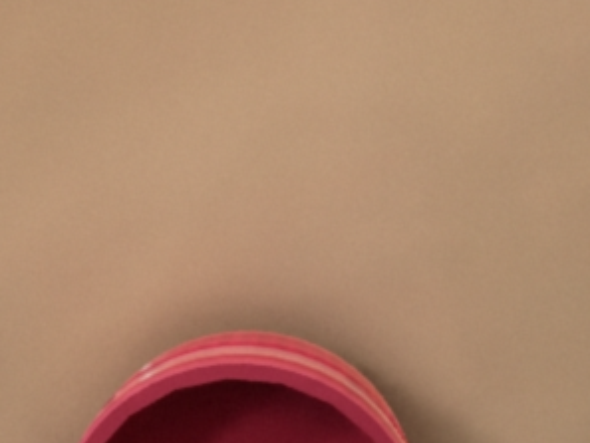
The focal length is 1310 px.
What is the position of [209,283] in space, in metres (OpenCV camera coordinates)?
(-0.010, 0.007, 0.157)

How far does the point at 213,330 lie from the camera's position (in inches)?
6.21

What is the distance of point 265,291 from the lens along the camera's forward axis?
157mm

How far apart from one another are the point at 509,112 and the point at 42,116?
0.178ft

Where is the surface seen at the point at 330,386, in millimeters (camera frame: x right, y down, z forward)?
(4, 18, 140)

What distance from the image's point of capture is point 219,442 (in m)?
0.158

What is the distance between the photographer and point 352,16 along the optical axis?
0.495ft

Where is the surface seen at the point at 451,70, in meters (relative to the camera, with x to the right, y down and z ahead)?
(0.018, -0.017, 0.152)

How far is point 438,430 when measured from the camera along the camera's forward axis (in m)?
0.159

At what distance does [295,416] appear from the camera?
0.157 metres

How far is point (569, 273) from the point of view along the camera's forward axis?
15.5cm

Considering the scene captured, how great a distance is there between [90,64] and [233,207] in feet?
0.076

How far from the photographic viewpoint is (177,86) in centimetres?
15.3

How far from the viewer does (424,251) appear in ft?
0.510
